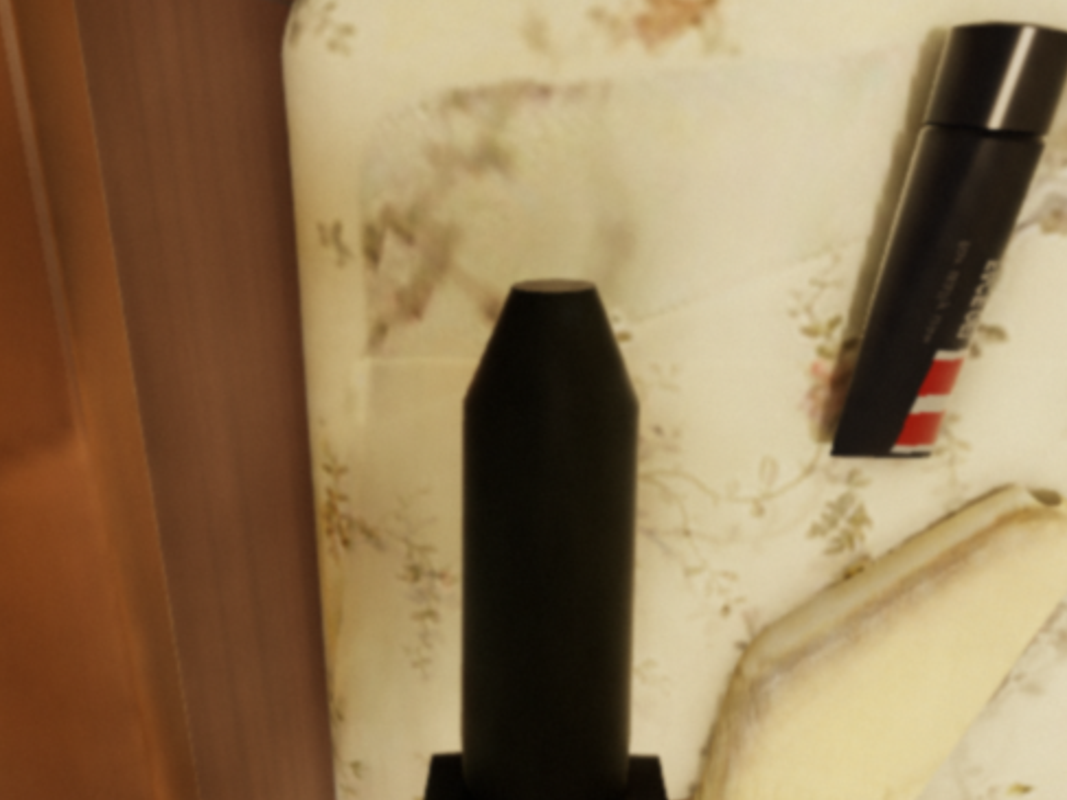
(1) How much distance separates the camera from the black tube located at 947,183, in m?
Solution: about 0.246 m
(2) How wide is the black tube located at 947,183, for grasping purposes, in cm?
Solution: about 3.2 cm
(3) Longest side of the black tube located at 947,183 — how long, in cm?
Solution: about 12.4 cm
